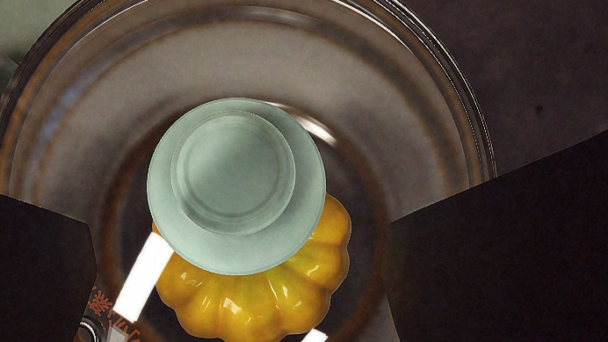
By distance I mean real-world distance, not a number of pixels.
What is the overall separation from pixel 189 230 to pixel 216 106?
3.5cm

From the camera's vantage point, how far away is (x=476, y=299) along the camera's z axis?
68mm

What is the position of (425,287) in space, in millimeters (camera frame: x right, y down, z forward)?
(17, 17, 86)

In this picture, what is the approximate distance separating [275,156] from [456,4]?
26.4 centimetres

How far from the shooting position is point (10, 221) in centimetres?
7.2

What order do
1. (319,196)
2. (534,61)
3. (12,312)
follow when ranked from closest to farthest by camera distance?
(12,312), (319,196), (534,61)

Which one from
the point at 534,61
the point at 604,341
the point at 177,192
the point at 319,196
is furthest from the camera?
the point at 534,61

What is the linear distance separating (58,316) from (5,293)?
1.9cm

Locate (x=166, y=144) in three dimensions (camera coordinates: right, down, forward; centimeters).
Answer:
(-3.8, -0.7, 16.0)

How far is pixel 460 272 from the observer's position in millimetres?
73

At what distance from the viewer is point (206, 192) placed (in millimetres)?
134

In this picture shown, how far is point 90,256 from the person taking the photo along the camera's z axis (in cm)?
10.4

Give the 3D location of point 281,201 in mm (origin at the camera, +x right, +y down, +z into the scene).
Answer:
(-5, 7, 136)

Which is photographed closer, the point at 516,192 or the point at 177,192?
the point at 516,192

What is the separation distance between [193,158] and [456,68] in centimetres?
9.3

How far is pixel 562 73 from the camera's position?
14.10 inches

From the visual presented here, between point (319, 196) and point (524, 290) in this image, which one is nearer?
point (524, 290)

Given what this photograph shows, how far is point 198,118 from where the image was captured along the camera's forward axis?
16.2cm

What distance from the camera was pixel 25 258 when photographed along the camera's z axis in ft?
0.251

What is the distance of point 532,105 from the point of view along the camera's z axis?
35.2 cm

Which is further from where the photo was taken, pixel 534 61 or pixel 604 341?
pixel 534 61
